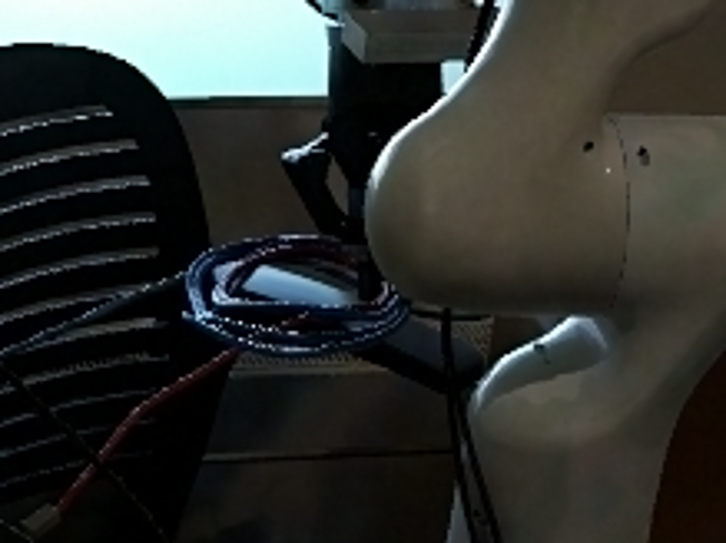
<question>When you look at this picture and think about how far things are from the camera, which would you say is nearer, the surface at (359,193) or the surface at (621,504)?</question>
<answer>The surface at (621,504).</answer>
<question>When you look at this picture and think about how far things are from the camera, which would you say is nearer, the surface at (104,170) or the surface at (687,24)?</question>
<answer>The surface at (687,24).</answer>
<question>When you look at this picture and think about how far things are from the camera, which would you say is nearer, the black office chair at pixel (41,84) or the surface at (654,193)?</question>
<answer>The surface at (654,193).</answer>
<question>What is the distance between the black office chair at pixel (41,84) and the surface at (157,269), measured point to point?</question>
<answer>0.16 m.</answer>
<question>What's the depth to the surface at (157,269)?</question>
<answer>3.76 m.</answer>
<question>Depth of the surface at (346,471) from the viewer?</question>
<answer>3.97 m.</answer>
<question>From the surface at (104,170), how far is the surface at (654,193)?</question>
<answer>0.87 m.</answer>
